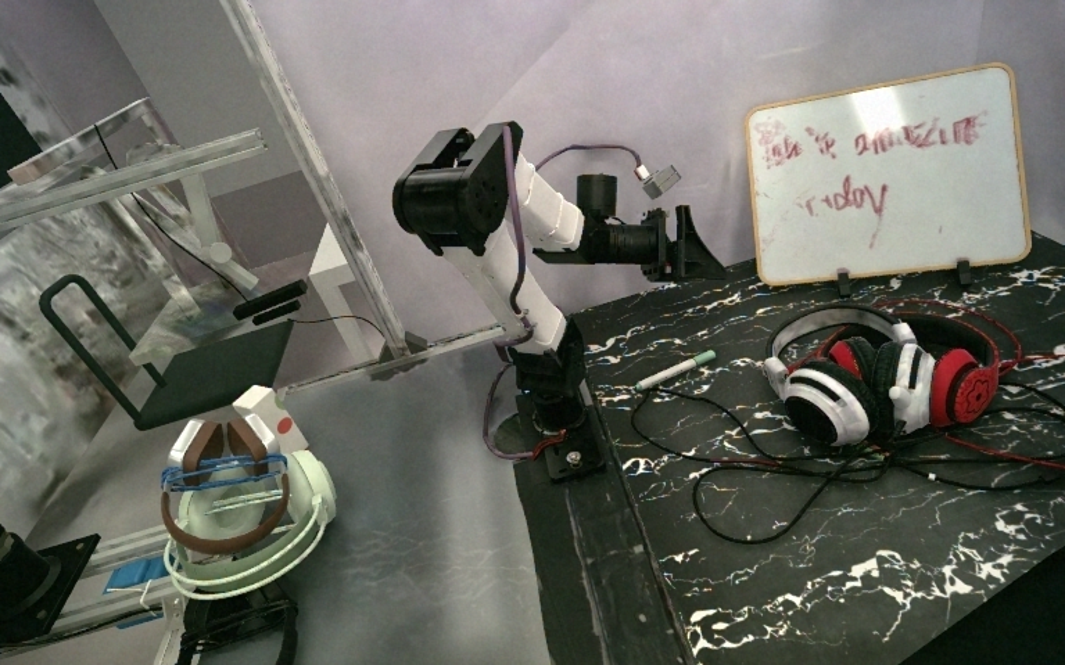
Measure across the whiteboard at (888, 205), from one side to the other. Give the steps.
Actual size ≈ 27.8 cm
Edges: (876, 84), (896, 274)
Apparent size = √((896 − 876)² + (274 − 84)²) = 191 px
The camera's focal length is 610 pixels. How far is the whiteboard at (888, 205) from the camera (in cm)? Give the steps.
Depth = focal length × actual size / apparent size = 610 × 27.8 / 191 = 88.8 cm
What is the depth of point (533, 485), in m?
0.754
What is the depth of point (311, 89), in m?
0.853
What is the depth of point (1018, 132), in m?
0.828
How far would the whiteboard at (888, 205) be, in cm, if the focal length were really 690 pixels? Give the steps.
Depth = focal length × actual size / apparent size = 690 × 27.8 / 191 = 100.4 cm
